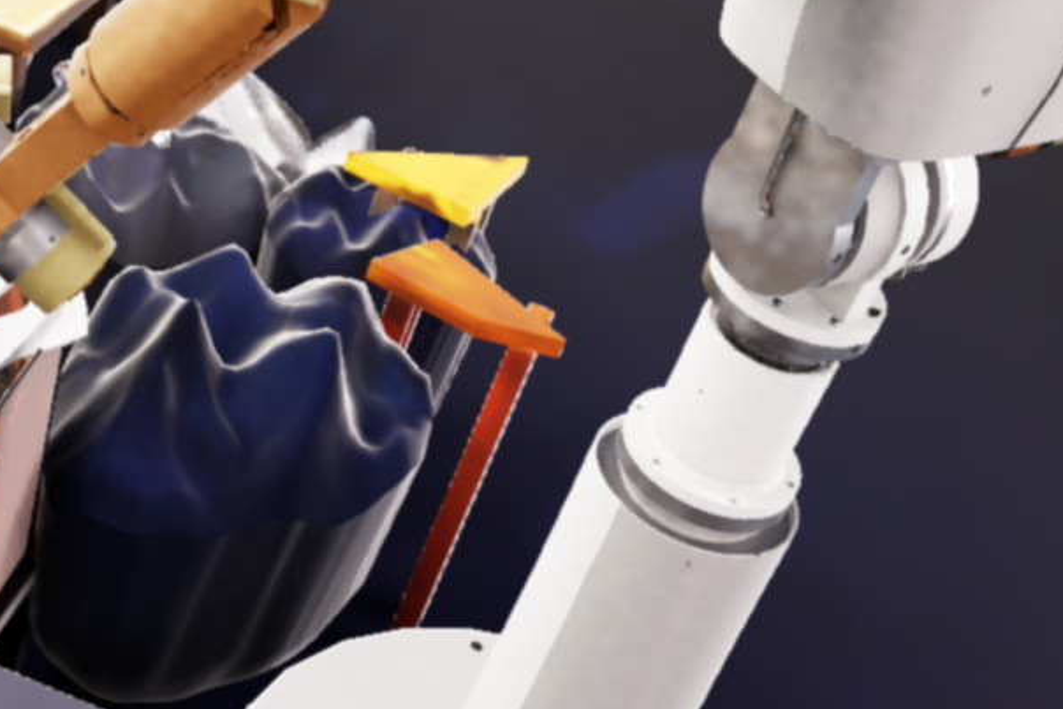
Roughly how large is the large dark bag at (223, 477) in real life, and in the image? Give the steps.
True size ≈ 43.6 cm
Edge pixels: (159, 701), (277, 293)
Size in the image = √((277 - 159)² + (701 - 293)²) = 425 px
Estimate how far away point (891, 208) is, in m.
1.22
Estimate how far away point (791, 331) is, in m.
1.26
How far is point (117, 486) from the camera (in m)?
1.76
